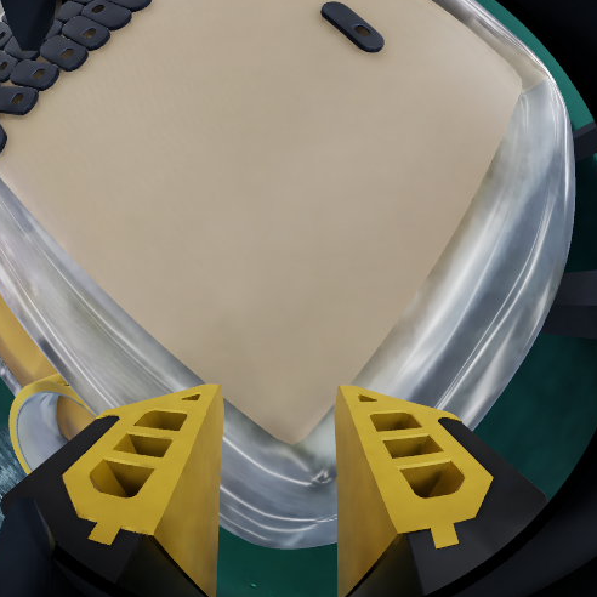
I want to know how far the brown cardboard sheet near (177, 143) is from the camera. 14.5 cm
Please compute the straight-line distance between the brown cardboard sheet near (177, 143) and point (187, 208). 3.6 cm
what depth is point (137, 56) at 14.0 cm
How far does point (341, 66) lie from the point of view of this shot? 15.5 cm
